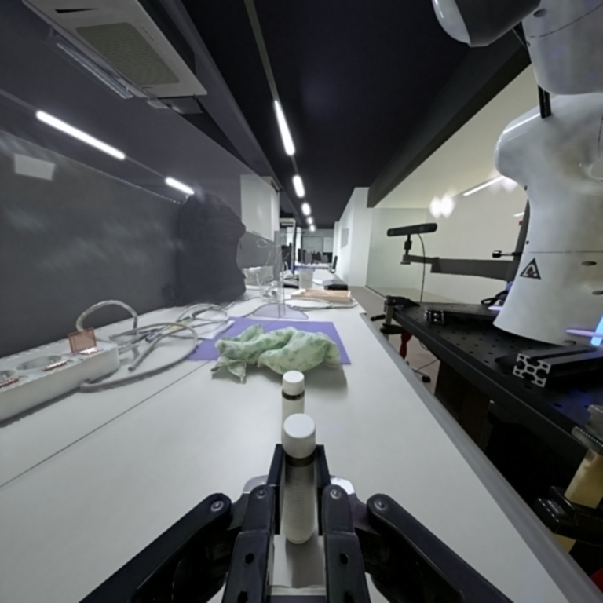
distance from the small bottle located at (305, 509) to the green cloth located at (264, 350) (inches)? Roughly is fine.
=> 9 in
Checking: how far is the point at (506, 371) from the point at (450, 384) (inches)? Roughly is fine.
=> 7 in
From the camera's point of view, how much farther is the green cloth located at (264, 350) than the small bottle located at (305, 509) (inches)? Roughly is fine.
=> 9 in
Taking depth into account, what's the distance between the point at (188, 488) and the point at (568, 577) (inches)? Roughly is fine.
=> 11 in
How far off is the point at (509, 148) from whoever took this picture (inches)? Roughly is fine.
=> 14 in
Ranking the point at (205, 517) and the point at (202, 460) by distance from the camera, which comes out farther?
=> the point at (202, 460)
